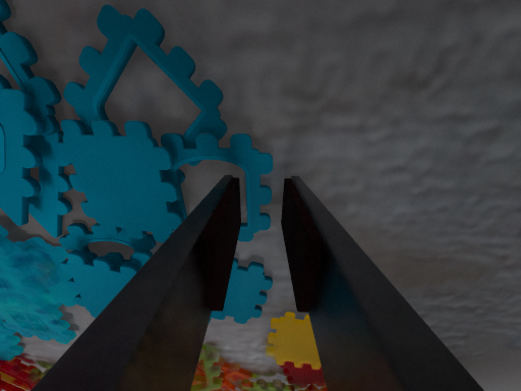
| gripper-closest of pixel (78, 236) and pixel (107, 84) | pixel (107, 84) |
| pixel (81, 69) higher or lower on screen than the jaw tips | higher |
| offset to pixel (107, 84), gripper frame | 6.0 cm to the left, 4.7 cm up, 0.7 cm forward |
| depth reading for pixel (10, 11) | 5.9 cm |
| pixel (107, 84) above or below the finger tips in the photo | above |
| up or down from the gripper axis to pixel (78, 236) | down |
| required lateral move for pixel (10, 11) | left |
